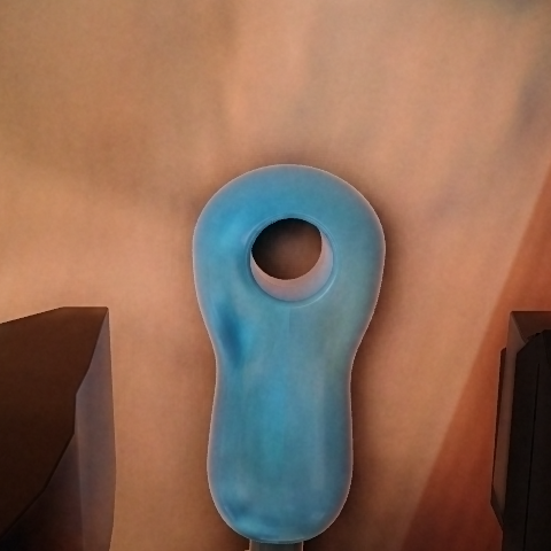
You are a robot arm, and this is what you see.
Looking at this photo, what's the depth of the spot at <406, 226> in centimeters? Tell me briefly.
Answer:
It's 11.8cm away.
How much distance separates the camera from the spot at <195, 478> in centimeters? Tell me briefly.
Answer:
Roughly 12.6cm.
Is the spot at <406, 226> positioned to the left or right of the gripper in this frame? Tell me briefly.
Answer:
Should be right.
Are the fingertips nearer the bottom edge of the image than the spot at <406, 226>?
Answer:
Yes.
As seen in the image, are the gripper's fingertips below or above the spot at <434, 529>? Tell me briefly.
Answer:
In the image, the gripper's fingertips are above the spot at <434, 529>.
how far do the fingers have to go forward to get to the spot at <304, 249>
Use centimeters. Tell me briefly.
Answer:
The spot at <304, 249> is 2.4cm ahead.
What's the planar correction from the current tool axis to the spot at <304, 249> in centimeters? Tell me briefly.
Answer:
0.0cm left and 1.5cm up, then it's aligned.
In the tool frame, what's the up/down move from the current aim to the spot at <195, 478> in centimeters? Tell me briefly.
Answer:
I'd say 1.8cm down.
